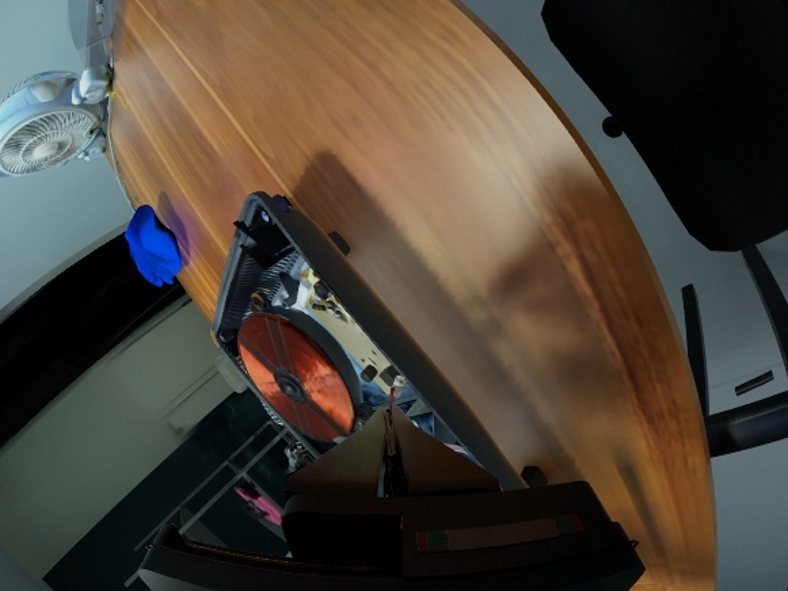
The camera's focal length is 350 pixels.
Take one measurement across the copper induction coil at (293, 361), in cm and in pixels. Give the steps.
Actual span ≈ 14.2 cm
Edges: (251, 306), (348, 432)
Span in the image = √((348 - 251)² + (432 - 306)²) = 159 px
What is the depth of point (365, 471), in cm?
7.7
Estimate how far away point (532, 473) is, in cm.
24.9
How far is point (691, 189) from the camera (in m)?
0.266
